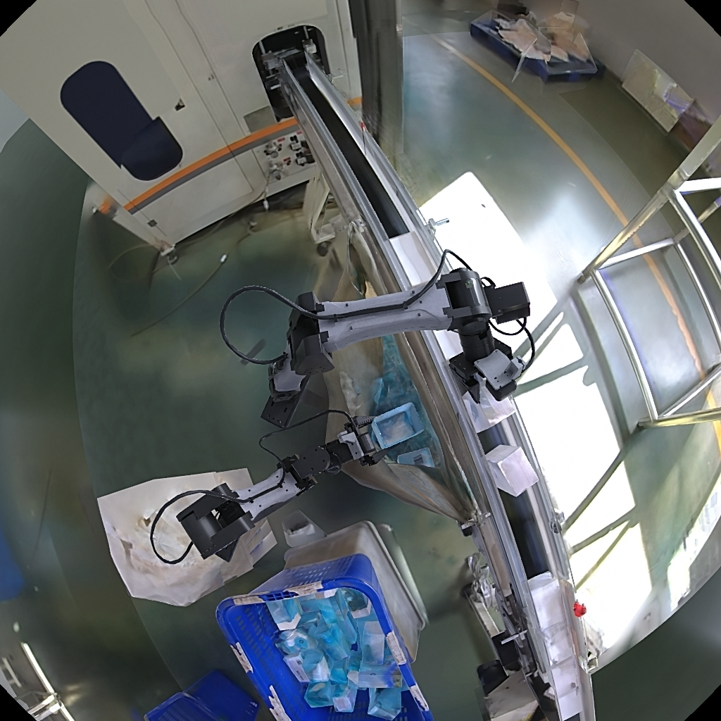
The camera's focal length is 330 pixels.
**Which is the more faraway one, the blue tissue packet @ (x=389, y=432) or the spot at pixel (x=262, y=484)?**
The blue tissue packet @ (x=389, y=432)

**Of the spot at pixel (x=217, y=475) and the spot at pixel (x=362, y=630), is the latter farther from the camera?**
No

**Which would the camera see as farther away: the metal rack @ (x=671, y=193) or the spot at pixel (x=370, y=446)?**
The metal rack @ (x=671, y=193)

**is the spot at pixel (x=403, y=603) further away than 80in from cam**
No

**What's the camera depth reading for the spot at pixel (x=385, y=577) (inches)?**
49.2in

